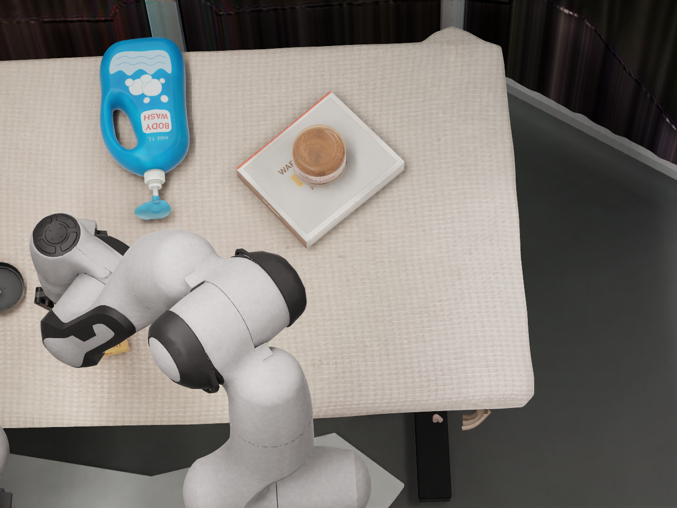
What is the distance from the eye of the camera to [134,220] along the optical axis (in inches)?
165.70

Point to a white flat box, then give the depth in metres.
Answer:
[355,183], 4.195 metres

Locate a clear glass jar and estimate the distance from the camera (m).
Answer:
(322, 154), 4.149 m

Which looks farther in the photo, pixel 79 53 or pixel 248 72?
pixel 79 53

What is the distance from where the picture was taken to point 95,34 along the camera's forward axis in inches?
186.72

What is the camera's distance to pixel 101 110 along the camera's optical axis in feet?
13.86

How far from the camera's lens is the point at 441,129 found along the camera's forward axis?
426.0 centimetres

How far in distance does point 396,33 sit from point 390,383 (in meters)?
0.97

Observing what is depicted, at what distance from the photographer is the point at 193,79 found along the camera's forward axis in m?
4.29

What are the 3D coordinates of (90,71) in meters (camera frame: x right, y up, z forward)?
(-0.396, 0.291, 4.302)

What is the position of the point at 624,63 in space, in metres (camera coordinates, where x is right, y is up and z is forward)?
(0.495, 0.329, 4.653)

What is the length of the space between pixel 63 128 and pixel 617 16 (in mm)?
958

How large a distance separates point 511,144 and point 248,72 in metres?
0.43

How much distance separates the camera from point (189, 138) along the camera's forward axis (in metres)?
4.26

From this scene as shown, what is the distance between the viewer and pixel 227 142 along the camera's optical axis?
4255 millimetres

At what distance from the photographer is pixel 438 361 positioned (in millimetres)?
4121

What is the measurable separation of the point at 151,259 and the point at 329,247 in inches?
28.65

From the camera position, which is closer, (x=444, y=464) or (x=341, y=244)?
(x=341, y=244)

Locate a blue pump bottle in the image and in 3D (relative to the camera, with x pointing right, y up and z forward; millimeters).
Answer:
(128,73), at (-329, 283, 4233)

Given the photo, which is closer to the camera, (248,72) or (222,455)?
(222,455)
